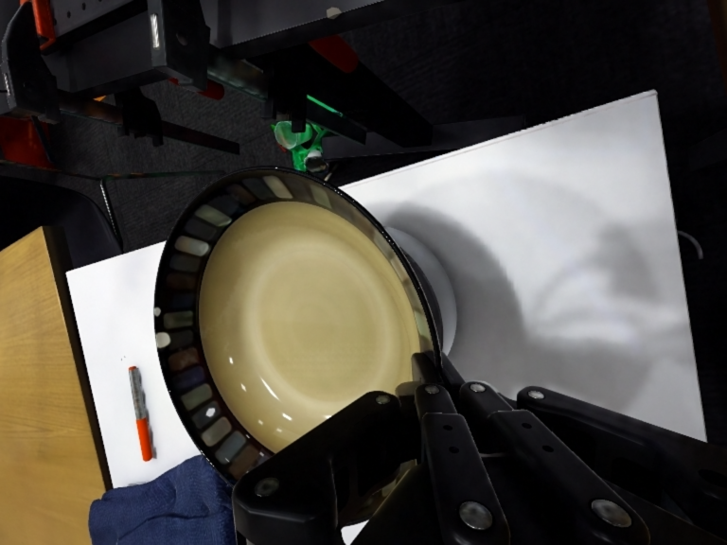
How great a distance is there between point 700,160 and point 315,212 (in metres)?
0.845

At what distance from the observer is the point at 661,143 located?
0.196 m

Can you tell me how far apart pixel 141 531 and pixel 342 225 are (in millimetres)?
530

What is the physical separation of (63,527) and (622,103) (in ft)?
3.605

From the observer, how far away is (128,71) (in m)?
0.284

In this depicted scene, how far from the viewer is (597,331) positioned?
0.221m

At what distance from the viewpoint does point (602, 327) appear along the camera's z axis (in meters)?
0.220

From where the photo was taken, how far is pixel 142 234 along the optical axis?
1.632 m

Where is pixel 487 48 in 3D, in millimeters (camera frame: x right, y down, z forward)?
(313, -567, 851)

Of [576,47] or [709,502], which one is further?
[576,47]

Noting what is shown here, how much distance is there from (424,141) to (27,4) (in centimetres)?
68.7

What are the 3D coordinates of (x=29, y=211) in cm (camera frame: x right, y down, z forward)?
(-94.9, -17.4, 95.7)

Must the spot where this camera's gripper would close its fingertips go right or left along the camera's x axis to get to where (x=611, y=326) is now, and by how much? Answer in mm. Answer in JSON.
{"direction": "right", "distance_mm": 129}

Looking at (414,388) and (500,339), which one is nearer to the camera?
(414,388)

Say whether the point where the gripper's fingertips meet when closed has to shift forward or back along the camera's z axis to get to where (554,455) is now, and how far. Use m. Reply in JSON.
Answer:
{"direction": "back", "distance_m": 0.087}

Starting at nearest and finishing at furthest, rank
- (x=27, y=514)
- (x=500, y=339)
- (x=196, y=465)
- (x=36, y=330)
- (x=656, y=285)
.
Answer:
(x=656, y=285), (x=500, y=339), (x=196, y=465), (x=36, y=330), (x=27, y=514)

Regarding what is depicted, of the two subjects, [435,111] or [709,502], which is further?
[435,111]

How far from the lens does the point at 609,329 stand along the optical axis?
218 mm

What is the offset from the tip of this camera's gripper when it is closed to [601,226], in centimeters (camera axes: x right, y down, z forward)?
(12.0, -7.7, 4.7)

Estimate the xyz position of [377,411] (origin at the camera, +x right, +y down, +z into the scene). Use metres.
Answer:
(0.004, 0.044, 0.107)

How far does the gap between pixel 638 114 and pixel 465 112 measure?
0.777m

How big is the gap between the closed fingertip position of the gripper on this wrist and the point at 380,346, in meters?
0.047

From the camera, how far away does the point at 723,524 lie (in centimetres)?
7.2

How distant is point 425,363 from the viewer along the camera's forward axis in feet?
0.489

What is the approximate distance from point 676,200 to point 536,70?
1.400 feet

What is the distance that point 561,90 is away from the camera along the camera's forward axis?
2.590 feet

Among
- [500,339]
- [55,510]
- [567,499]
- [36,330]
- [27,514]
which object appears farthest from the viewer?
[27,514]
